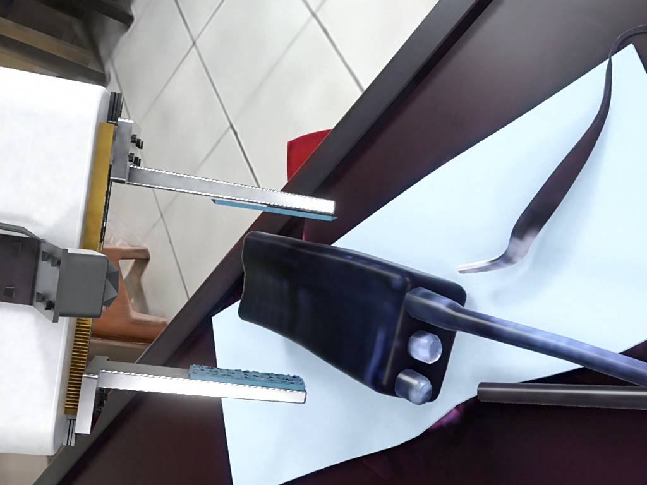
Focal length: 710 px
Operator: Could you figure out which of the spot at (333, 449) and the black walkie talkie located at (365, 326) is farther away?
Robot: the spot at (333, 449)
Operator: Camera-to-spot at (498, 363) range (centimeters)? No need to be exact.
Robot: 29 cm
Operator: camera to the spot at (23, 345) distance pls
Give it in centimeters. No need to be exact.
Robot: 29 cm
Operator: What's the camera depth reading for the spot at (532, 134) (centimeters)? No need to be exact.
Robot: 30 cm
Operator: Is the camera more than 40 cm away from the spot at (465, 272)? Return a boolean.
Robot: false
